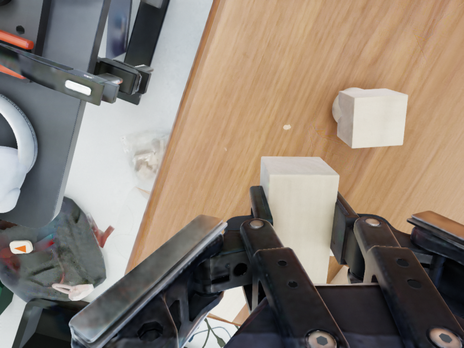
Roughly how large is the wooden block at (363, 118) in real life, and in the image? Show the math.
Physical size ≈ 3.8 cm
Edge pixels: (338, 118), (405, 118)
Size in pixels = 405 - 338 = 67 px
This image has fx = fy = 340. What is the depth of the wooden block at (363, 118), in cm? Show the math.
Depth = focal length · physical size / size in pixels = 340 · 3.8 / 67 = 19.3 cm
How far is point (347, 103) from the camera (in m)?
0.199
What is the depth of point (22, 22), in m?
0.254
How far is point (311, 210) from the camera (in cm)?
14.6
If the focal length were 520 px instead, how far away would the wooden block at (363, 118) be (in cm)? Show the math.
Depth = focal length · physical size / size in pixels = 520 · 3.8 / 67 = 29.5 cm
